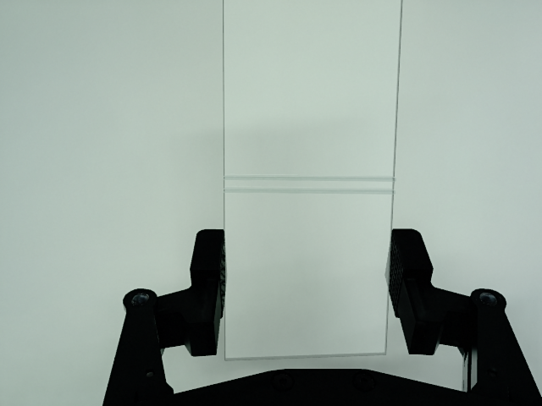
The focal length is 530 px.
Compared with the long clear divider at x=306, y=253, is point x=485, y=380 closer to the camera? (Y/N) Y
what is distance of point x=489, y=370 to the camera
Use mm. 112
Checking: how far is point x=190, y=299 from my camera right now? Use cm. 13.3
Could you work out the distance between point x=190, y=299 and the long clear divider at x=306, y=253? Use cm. 3.8
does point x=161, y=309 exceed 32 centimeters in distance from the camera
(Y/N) N
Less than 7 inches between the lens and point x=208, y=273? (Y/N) Y
